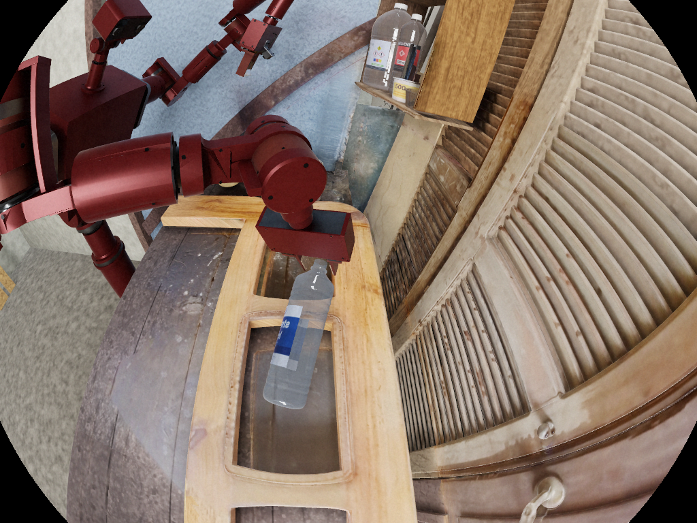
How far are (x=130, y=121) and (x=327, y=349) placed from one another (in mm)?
789

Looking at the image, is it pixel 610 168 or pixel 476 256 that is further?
pixel 476 256

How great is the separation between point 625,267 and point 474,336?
0.367 metres

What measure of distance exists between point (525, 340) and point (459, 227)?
0.352m

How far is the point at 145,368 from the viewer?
0.400m

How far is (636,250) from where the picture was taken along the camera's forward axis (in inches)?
7.93

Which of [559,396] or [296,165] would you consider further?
[559,396]

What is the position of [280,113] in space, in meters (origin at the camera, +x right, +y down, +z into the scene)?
(-0.287, -0.621, 0.963)

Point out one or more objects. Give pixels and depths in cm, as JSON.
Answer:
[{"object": "clear bottle", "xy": [312, 294], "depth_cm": 44.0}, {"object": "louvred door", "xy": [561, 206], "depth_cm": 34.2}]

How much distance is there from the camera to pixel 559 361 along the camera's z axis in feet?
1.005

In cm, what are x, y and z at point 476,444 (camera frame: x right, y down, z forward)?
(26.5, 37.8, 40.9)

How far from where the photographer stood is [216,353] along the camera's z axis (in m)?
0.411

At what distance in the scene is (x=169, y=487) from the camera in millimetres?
256

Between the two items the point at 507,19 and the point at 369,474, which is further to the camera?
the point at 507,19

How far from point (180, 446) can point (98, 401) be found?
22.6 cm

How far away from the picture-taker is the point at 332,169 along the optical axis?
1.185m

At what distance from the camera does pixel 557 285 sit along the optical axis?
0.344 metres

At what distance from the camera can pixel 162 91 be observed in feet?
1.936
